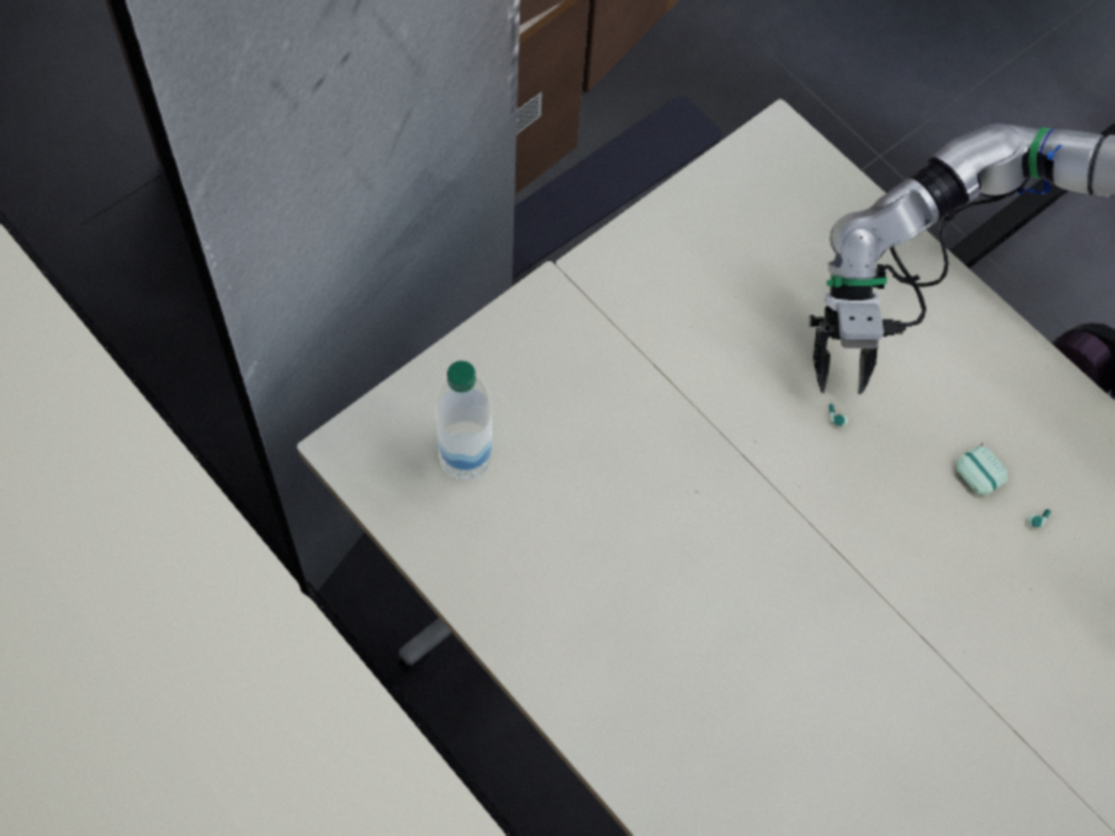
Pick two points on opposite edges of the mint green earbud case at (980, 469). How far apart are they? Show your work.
True size: about 5.5 cm
Opposite edges: (966, 452), (997, 488)
Apparent size = sqrt((997 - 966)^2 + (488 - 452)^2) = 48 px
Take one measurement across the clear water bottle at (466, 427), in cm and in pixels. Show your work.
True size: about 6.1 cm
Opposite edges: (437, 429), (492, 427)
Apparent size = sqrt((492 - 437)^2 + (429 - 427)^2) = 55 px
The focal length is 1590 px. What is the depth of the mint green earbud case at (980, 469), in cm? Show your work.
Distance from the camera = focal length * true size / apparent size = 1590 * 5.5 / 48 = 182.2 cm
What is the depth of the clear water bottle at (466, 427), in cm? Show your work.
Distance from the camera = focal length * true size / apparent size = 1590 * 6.1 / 55 = 176.3 cm
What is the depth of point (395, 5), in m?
1.679
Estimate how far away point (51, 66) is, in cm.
302.6
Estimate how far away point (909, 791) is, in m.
1.723
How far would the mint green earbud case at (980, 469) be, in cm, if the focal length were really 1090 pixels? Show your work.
Distance from the camera = focal length * true size / apparent size = 1090 * 5.5 / 48 = 124.9 cm
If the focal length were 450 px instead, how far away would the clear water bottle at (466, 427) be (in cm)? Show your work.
Distance from the camera = focal length * true size / apparent size = 450 * 6.1 / 55 = 49.9 cm
